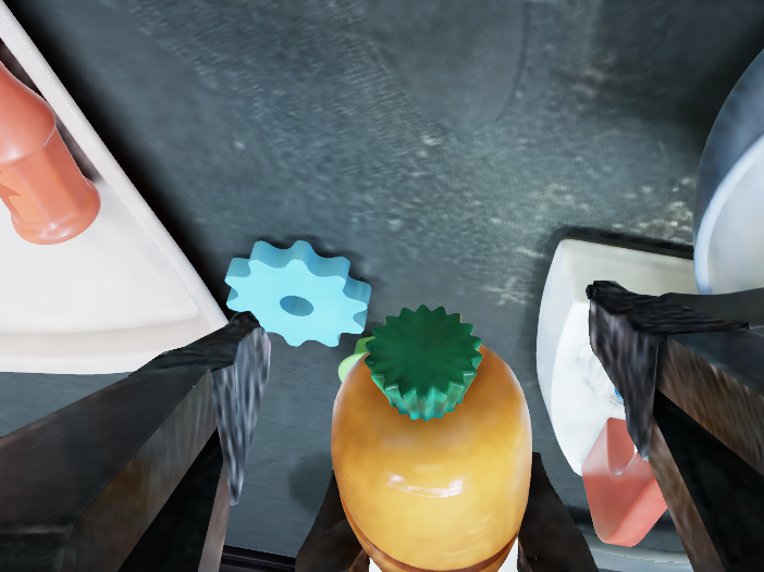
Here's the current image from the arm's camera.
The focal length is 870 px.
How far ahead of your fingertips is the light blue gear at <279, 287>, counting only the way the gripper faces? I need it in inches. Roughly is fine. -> 5 in
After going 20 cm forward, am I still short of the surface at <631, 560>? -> no
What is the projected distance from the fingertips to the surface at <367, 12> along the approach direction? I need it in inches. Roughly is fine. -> 4 in
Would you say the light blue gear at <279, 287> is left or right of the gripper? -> left
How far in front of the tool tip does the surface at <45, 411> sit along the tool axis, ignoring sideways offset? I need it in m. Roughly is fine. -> 0.21 m
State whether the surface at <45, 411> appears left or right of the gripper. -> left
